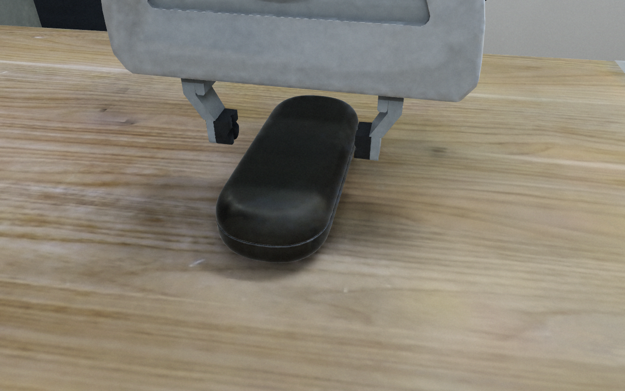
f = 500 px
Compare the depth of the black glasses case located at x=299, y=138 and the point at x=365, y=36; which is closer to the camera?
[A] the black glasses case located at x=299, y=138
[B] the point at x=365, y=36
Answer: [B]
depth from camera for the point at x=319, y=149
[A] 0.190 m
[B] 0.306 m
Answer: [B]
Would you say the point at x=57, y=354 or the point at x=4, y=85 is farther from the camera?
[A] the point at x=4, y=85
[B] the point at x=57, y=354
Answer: [A]
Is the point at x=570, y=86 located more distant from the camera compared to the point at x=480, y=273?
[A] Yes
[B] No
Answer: [A]
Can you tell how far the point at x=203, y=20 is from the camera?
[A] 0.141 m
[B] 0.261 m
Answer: [B]
